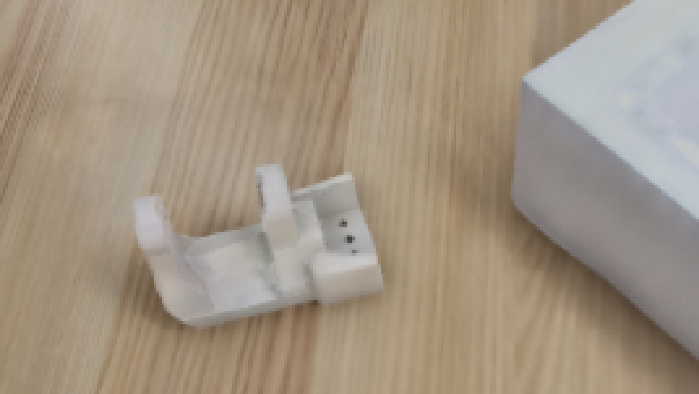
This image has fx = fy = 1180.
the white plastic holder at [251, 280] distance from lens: 0.46 m
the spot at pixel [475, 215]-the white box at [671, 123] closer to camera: the white box at [671, 123]
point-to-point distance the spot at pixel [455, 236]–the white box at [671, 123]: 0.11 m
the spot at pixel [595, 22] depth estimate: 0.54 m
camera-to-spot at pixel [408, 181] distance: 0.50 m
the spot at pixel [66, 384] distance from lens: 0.45 m
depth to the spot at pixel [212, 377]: 0.45 m
